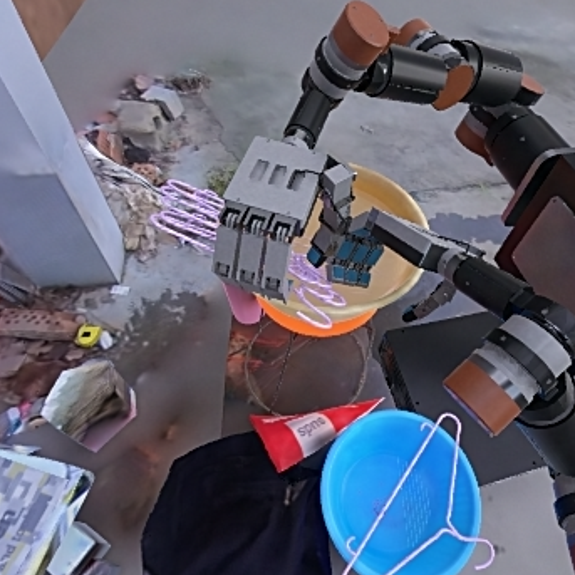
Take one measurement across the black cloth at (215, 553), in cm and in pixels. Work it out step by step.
Physical size ≈ 40.6 cm
Opposite edges: (141, 561), (328, 542)
Size in the image = √((328 - 141)² + (561 - 542)²) = 188 px
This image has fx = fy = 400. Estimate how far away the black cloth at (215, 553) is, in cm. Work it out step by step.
Depth = focal length · physical size / size in the image = 400 · 40.6 / 188 = 86.4 cm
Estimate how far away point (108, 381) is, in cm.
121.3
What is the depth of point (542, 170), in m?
0.743
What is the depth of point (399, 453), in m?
1.055
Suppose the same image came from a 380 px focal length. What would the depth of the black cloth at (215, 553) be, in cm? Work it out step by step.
Depth = focal length · physical size / size in the image = 380 · 40.6 / 188 = 82.1 cm
